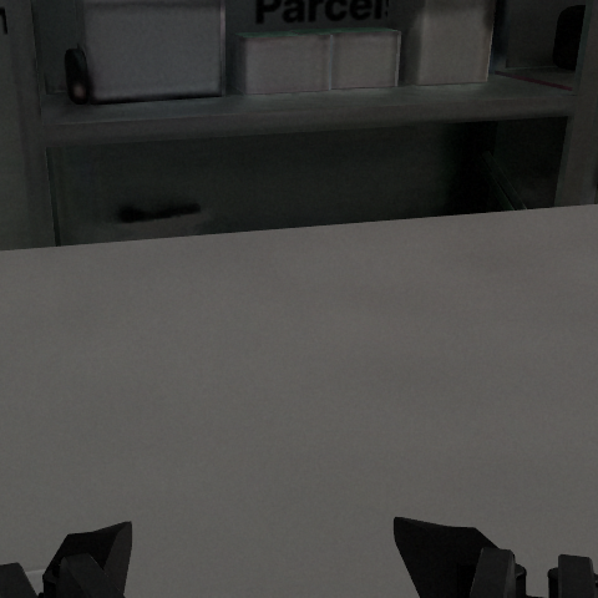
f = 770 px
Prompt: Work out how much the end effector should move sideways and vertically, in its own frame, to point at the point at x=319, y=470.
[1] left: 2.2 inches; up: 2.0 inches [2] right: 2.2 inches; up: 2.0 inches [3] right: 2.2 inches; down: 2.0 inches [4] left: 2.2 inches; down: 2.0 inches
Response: 3

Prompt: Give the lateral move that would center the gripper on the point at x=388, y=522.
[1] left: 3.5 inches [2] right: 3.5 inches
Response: 2

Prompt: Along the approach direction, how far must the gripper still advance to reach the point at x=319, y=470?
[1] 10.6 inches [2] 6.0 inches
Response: 1

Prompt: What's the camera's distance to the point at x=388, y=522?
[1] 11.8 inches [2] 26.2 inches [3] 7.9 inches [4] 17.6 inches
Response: 4

